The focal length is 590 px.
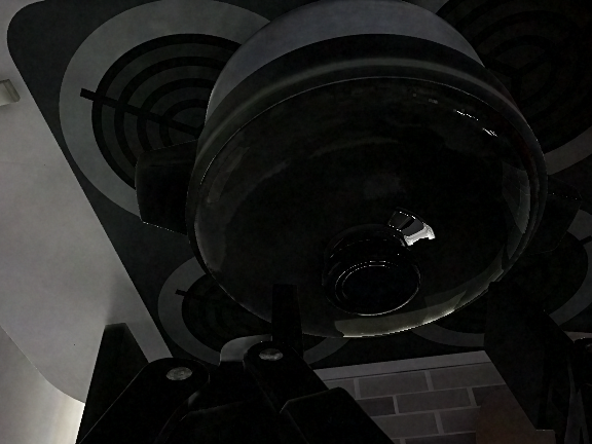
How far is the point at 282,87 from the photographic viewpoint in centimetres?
17.2

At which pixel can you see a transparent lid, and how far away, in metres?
(392, 188), 0.181 metres

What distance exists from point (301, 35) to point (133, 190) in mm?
120

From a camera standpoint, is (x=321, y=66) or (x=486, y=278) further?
(x=486, y=278)

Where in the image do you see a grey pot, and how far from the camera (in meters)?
[252, 84], 0.184 meters

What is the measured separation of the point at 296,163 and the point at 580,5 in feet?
0.428

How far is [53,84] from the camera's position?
23.5 cm

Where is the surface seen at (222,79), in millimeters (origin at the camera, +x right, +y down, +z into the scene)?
(-27, -53, 220)

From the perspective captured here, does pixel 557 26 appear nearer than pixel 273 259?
No

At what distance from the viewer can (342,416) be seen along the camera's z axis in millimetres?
92

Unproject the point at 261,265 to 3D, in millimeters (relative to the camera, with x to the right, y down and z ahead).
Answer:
(-12, 15, 203)

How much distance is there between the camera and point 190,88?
23.9 centimetres

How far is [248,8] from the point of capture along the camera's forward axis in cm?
21.8

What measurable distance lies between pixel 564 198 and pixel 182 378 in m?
0.161

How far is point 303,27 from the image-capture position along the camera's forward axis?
200mm

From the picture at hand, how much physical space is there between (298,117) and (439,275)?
0.079m

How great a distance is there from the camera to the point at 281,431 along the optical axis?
100 mm

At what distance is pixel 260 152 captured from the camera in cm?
17.5

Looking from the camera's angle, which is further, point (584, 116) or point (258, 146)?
point (584, 116)
